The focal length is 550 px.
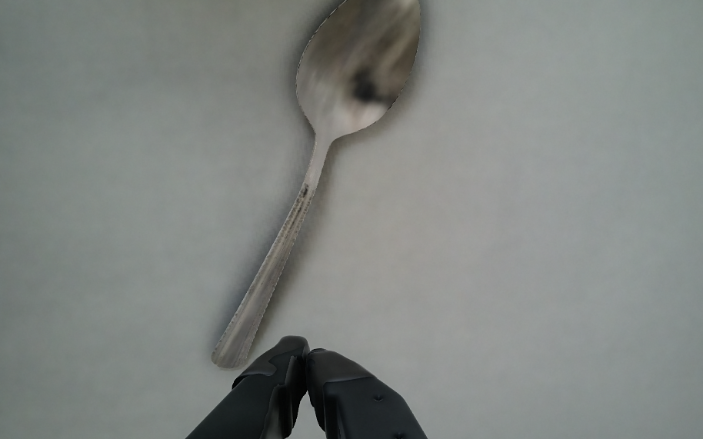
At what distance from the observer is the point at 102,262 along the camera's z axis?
7.07 inches

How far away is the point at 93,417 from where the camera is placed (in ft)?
0.672

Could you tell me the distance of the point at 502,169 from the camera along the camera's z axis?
193 mm

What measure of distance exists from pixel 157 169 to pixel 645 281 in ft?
0.650

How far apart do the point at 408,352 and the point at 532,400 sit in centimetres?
7.0

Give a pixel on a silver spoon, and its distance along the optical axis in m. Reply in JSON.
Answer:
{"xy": [343, 71], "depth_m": 0.166}

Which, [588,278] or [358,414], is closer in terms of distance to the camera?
[358,414]

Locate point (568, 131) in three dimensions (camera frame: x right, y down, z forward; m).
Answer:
(0.077, -0.031, 0.192)

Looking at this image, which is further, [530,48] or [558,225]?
[558,225]

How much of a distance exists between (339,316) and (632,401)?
158mm

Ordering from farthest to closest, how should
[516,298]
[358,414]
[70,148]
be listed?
[516,298]
[70,148]
[358,414]

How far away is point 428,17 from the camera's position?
166 mm

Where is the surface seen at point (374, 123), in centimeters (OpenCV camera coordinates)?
(0.8, -3.1, 17.7)

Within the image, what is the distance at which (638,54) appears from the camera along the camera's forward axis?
18.4cm

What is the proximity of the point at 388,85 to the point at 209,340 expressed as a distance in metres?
0.111

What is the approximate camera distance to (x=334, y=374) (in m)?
0.102

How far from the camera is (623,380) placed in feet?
0.829

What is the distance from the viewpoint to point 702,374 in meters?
0.262
